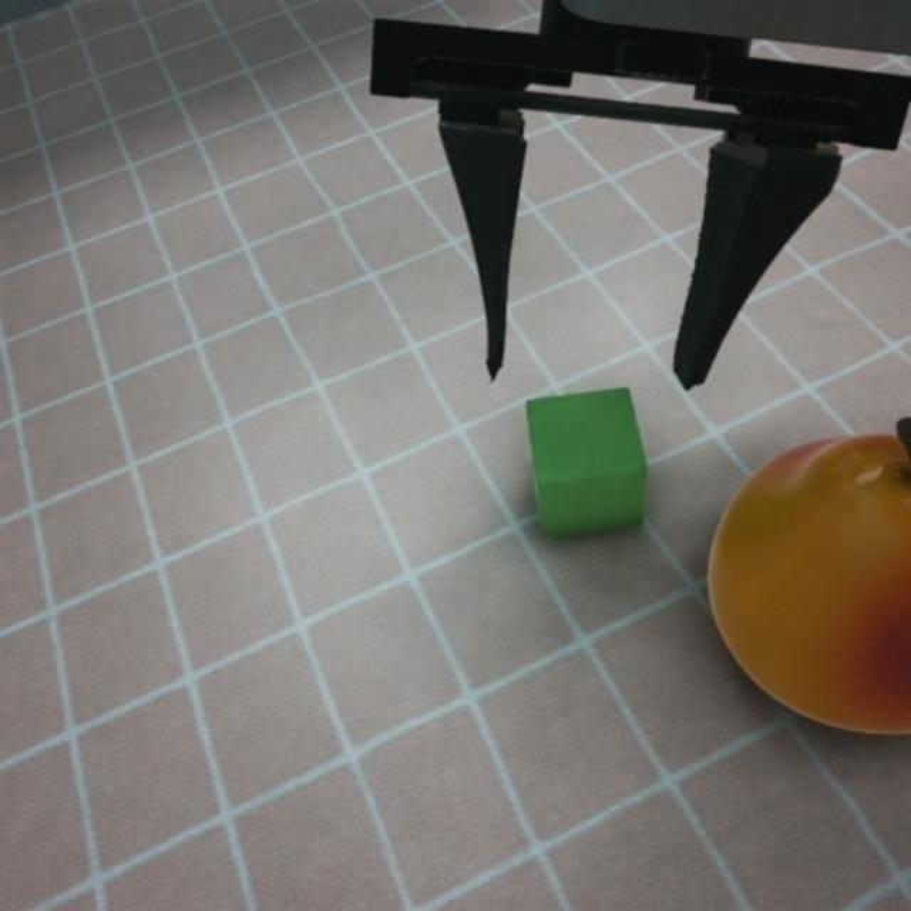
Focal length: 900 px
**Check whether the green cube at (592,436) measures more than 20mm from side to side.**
yes

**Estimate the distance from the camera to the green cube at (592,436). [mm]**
278mm

